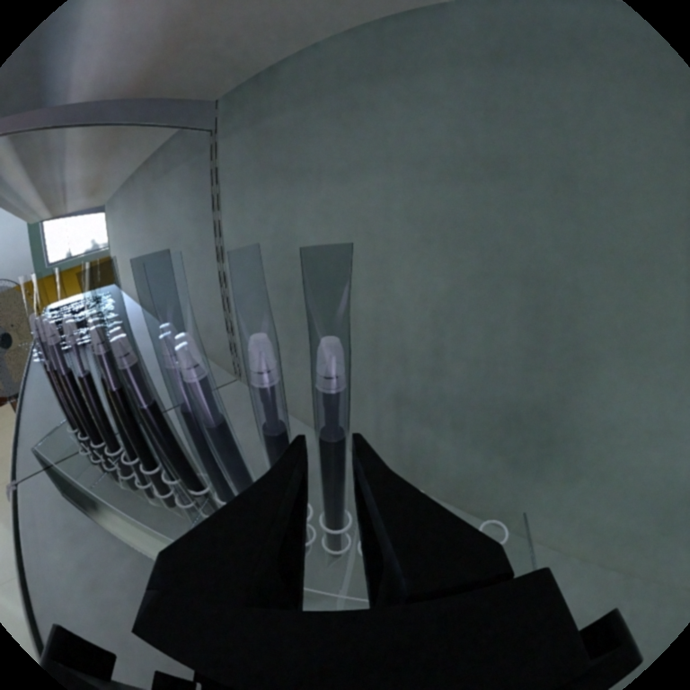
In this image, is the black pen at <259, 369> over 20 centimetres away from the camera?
nope

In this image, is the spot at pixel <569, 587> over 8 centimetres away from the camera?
yep

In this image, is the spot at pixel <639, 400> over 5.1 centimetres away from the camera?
yep

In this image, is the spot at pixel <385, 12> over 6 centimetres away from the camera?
yep

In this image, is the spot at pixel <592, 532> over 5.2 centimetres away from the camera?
yep

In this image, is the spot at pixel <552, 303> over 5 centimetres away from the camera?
yep

